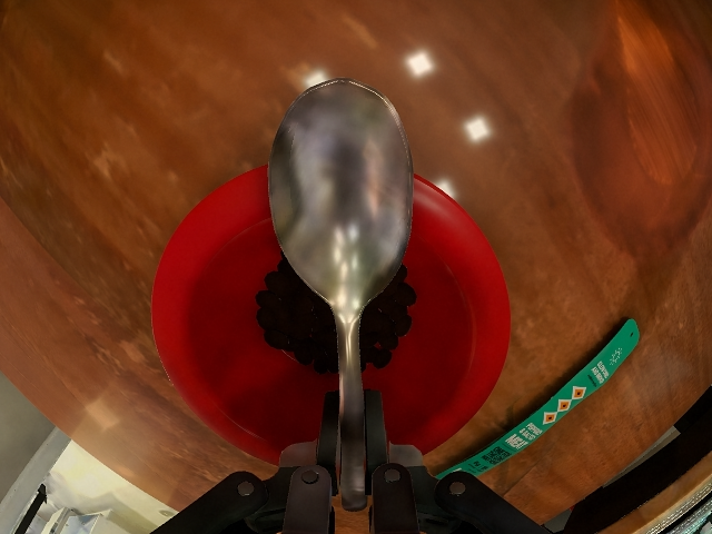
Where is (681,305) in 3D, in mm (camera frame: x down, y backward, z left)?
(30, -186, -258)

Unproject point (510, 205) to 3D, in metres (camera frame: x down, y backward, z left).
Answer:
(-0.031, -0.158, -0.077)

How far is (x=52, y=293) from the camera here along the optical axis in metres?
0.171

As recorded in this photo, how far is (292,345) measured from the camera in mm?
175

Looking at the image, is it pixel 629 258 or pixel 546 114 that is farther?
pixel 629 258

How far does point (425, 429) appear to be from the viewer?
0.150 meters

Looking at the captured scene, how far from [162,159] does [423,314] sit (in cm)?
15.1

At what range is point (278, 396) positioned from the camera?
0.169 metres

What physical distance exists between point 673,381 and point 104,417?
51.2cm

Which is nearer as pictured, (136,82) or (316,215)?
(316,215)

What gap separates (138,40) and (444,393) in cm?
23.1

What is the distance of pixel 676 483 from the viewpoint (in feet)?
0.782

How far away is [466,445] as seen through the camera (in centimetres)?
22.1

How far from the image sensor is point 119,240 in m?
0.160

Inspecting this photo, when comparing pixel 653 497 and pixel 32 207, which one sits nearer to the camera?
pixel 32 207

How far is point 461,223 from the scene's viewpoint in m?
0.112

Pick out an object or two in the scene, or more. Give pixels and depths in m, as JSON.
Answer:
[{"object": "silver spoon", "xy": [339, 125], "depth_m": 0.084}, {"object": "green packet", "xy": [582, 385], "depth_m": 0.189}]

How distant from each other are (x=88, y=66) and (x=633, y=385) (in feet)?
1.444
